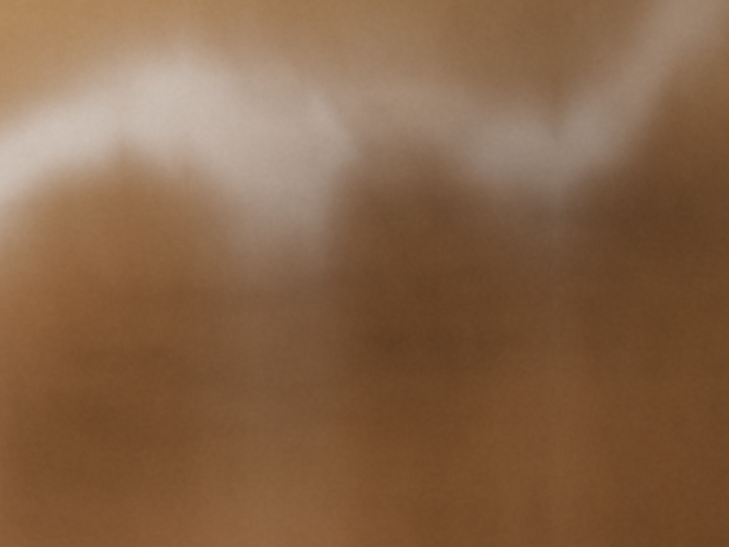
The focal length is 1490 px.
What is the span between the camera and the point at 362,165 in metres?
0.05

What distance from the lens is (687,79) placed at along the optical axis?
0.171ft

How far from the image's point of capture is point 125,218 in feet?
0.18

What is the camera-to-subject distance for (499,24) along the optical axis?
53 millimetres

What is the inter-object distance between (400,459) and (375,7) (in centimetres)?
1.7

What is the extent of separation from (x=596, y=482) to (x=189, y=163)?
19 mm

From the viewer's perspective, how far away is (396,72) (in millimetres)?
53

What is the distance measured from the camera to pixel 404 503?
5.6cm

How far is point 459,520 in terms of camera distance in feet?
0.18

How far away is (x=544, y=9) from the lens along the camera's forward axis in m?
0.05

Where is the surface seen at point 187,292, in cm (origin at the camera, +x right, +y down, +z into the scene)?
(-0.6, 0.1, 5.4)

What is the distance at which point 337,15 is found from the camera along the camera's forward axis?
2.09 inches

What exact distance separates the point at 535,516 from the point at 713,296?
0.01 metres

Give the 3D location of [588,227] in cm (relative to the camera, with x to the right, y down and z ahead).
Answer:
(0.8, -0.2, 5.2)

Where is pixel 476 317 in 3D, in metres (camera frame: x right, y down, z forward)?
(0.004, 0.002, 0.054)
